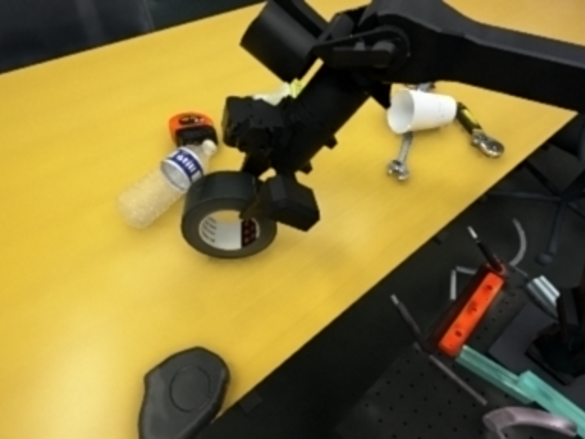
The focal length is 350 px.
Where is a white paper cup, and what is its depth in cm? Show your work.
Pixel: (421, 104)
Edges: (421, 91), (421, 129)
Apparent span = 129 - 91 = 38 px
True span ≈ 7.0 cm
Distance = focal length × true span / apparent span = 350 × 7.0 / 38 = 64.5 cm
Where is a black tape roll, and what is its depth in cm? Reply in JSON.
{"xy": [249, 238], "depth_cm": 49.1}
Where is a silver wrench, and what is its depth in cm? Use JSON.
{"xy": [399, 166], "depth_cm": 64.0}
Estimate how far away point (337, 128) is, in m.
0.359
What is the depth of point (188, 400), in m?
0.368
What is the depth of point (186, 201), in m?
0.450
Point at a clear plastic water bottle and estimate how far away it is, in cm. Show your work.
Pixel: (168, 183)
Edges: (122, 219), (208, 145)
Apparent span = √((208 - 122)² + (219 - 145)²) = 113 px
True span ≈ 18.7 cm
Distance = focal length × true span / apparent span = 350 × 18.7 / 113 = 57.9 cm
